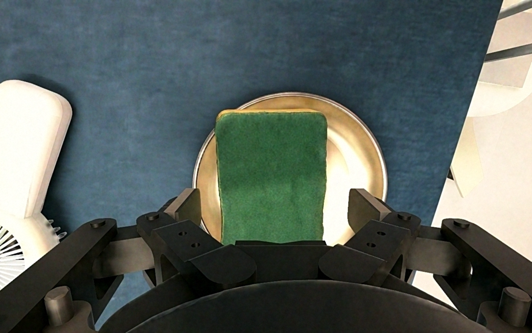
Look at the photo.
- How far is the point at [353, 146] displaced sideways from the gripper fingers? Round it.
- 6 cm to the right
- Going 9 cm along the direction the fingers point: short of the point at [419, 115] still? (yes/no)
- No
- How far laterally do the gripper fingers have to travel to be aligned with the point at [419, 115]? Round it.
- 11 cm to the right
- Must the jaws be moved left so they line up with the point at [8, 167]? (yes/no)
- Yes
